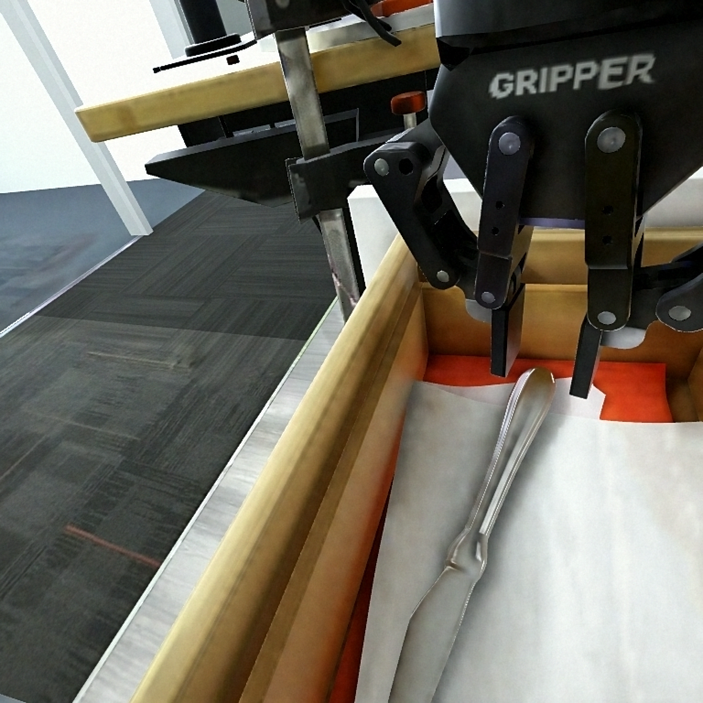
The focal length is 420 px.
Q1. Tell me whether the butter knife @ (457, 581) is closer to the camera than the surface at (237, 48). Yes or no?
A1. yes

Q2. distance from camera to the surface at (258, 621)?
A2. roughly 12.9 cm

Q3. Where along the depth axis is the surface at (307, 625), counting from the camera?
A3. roughly 13.1 cm

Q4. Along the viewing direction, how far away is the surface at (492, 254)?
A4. roughly 14.3 cm

